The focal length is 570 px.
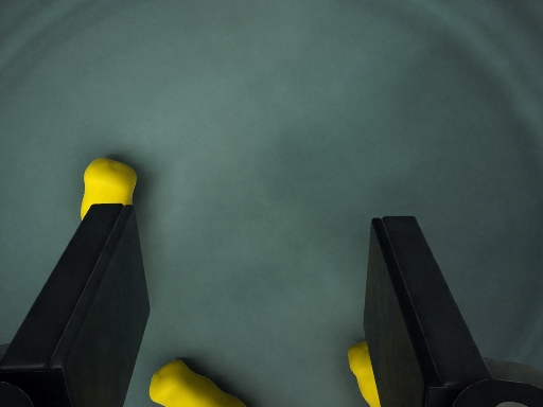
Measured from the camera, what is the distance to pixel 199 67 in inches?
5.64

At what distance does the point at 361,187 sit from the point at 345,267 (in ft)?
0.086

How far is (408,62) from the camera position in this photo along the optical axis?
143 millimetres

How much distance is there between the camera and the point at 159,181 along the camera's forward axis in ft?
0.515

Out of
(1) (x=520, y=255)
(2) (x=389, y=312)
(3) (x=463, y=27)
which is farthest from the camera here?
(1) (x=520, y=255)

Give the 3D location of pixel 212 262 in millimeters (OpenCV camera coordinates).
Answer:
(-17, 17, 168)

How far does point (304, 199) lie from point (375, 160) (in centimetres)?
2.2

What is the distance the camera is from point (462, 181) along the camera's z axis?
15.7 centimetres

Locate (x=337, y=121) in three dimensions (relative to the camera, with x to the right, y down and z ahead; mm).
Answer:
(17, -21, 150)

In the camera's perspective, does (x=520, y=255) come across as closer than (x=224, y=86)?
No

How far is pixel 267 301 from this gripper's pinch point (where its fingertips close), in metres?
0.080

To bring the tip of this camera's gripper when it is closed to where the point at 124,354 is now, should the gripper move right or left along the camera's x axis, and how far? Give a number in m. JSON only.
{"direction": "left", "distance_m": 0.019}

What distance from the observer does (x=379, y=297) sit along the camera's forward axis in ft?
0.275

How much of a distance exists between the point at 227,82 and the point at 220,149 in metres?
0.018

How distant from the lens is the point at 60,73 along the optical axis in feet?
0.472

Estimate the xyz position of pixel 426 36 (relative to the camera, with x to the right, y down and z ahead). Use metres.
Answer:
(0.038, -0.041, 0.140)

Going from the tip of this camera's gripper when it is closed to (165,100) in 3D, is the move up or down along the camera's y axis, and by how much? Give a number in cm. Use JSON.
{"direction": "up", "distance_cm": 3.8}

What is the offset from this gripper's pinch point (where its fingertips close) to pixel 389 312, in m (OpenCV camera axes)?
(0.018, 0.003, -0.020)

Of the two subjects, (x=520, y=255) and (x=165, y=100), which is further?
(x=520, y=255)

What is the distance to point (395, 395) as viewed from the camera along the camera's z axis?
2.86 inches

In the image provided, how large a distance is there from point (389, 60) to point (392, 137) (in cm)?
2.0

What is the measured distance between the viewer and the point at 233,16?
0.453 ft

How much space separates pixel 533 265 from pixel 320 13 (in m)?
0.097

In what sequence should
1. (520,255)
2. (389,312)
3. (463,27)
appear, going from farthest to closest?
(520,255)
(463,27)
(389,312)

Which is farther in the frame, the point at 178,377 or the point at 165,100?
the point at 178,377

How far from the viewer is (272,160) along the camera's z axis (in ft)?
0.506

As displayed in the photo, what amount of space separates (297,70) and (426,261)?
7.9cm
